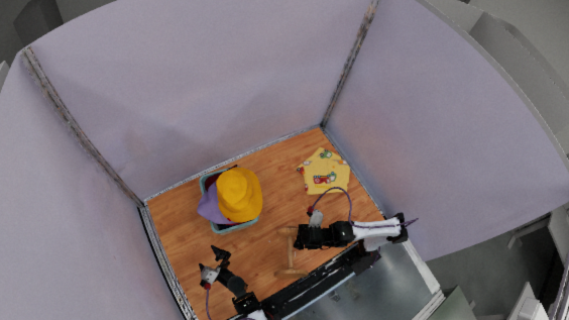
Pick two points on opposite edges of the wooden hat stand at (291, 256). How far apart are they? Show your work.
Actual span ≈ 23.9 cm
Opposite edges: (291, 225), (291, 278)
Span in the image = 278 − 225 = 53 px
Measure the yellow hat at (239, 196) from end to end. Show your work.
Actual span ≈ 22.6 cm
Opposite edges: (237, 167), (242, 221)
Span in the image = √((242 − 237)² + (221 − 167)²) = 54 px
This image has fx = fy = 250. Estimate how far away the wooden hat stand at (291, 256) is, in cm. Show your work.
Distance = focal length × actual span / span in the image = 250 × 23.9 / 53 = 112.7 cm
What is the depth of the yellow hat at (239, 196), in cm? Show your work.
Distance = focal length × actual span / span in the image = 250 × 22.6 / 54 = 104.6 cm
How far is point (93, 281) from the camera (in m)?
0.43
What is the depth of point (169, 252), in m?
1.05
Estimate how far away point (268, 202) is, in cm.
126.0
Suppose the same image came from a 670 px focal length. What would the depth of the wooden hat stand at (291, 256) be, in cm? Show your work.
Distance = focal length × actual span / span in the image = 670 × 23.9 / 53 = 302.1 cm
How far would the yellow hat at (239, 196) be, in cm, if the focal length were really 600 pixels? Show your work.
Distance = focal length × actual span / span in the image = 600 × 22.6 / 54 = 251.1 cm
